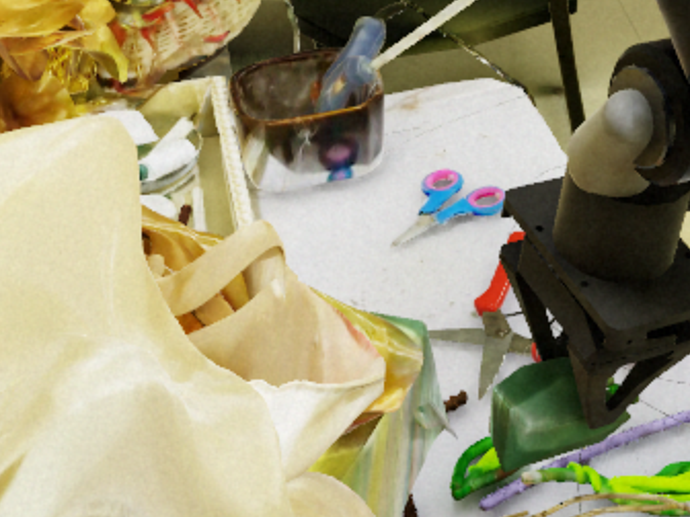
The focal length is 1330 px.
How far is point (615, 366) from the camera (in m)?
0.593
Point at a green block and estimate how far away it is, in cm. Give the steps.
Pixel: (543, 423)
Opposite edges: (539, 361), (568, 453)
Size in the image = √((568 − 539)² + (453 − 361)²) = 96 px
Real size ≈ 4.7 cm
Depth = focal length × real size ÷ size in the image = 1330 × 4.7 ÷ 96 = 65.1 cm
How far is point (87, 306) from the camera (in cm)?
48.7
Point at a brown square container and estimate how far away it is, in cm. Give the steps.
Pixel: (317, 144)
Opposite edges: (236, 132), (383, 103)
Size in the image = √((383 − 236)² + (132 − 103)²) = 150 px
Real size ≈ 12.2 cm
Depth = focal length × real size ÷ size in the image = 1330 × 12.2 ÷ 150 = 108.2 cm
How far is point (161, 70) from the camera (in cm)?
115.7
